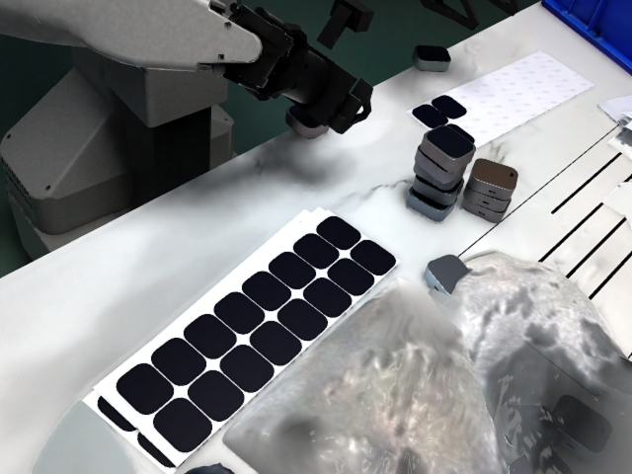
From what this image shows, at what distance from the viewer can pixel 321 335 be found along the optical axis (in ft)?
2.372

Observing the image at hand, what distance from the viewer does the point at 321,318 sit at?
2.393 ft

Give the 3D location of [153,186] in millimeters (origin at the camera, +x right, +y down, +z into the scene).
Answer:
(-313, -98, 1285)

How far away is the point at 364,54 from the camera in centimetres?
246.4

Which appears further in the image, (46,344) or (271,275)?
(271,275)

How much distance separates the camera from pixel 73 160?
1319mm

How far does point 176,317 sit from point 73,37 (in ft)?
0.988

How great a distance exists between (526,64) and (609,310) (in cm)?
51.9

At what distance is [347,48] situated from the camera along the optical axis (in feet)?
8.121

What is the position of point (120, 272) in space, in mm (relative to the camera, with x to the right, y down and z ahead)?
(-218, 39, 744)

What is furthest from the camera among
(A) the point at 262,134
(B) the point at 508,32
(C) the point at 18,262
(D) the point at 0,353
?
(A) the point at 262,134

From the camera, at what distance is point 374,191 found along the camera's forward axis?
88.7cm

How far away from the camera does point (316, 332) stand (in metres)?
0.717

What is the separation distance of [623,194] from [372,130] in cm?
36.7

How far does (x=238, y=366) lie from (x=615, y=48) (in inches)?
36.92

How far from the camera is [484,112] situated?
1036 mm

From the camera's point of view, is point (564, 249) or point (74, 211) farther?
point (74, 211)

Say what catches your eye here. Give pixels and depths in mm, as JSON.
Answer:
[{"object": "black pad sheet", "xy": [233, 323], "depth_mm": 710}, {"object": "white backing sheet", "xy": [484, 116], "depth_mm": 1029}]
